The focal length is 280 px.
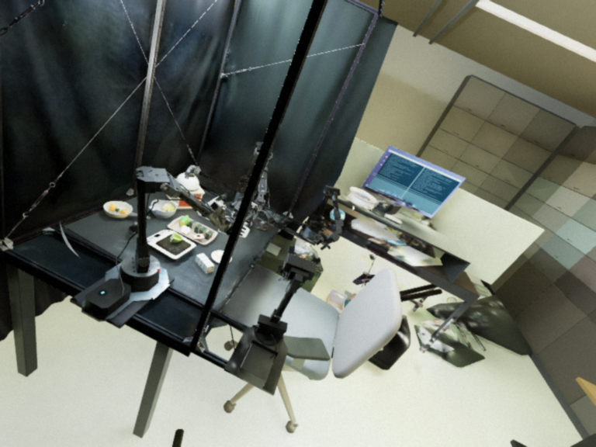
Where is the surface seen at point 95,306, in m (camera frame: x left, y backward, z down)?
(0.616, -0.847, 0.252)

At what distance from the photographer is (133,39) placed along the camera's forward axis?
1.06m

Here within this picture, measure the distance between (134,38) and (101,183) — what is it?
24.34 inches

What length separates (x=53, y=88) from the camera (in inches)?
34.64

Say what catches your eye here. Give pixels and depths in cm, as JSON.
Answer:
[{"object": "rectangular kitchenware", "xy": [177, 251], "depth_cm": 122.6}]

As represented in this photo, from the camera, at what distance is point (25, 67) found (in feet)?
2.58

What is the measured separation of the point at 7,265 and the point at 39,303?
361 millimetres

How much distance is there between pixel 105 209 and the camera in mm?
1297

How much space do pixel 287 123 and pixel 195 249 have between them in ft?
3.17

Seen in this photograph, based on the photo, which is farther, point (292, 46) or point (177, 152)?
point (177, 152)

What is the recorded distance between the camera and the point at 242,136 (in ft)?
6.11

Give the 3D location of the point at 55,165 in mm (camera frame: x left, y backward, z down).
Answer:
(878, -1007, -209)

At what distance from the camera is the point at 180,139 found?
1.68m

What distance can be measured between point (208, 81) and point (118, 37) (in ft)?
2.29

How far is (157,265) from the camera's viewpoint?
102.9 cm

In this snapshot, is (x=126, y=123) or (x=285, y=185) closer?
(x=126, y=123)

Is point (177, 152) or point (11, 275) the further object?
point (177, 152)

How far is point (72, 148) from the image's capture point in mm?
1038
